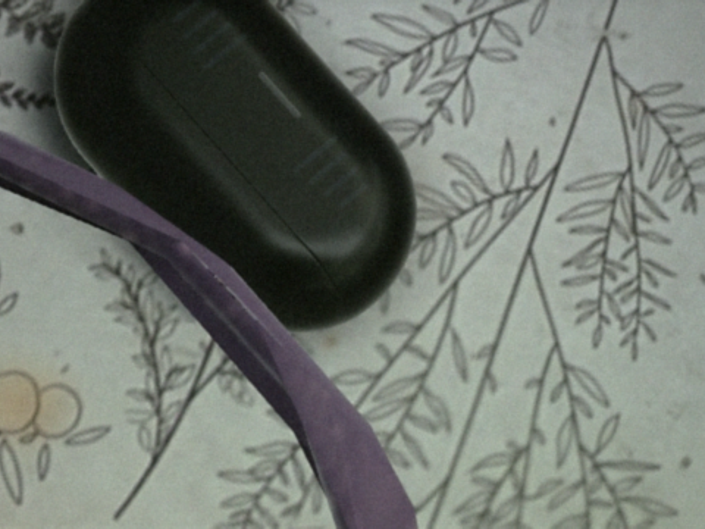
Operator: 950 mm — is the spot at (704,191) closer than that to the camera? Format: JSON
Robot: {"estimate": true}
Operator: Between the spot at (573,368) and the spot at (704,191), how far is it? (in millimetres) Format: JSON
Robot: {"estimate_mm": 39}
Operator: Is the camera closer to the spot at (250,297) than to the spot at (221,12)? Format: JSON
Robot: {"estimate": true}
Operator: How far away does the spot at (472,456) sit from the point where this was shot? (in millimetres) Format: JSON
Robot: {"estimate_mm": 619}
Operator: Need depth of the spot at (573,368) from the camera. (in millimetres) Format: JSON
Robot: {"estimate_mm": 626}
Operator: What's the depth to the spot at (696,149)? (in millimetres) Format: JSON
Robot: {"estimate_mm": 639}
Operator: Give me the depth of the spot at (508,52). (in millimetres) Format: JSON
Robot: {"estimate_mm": 638}
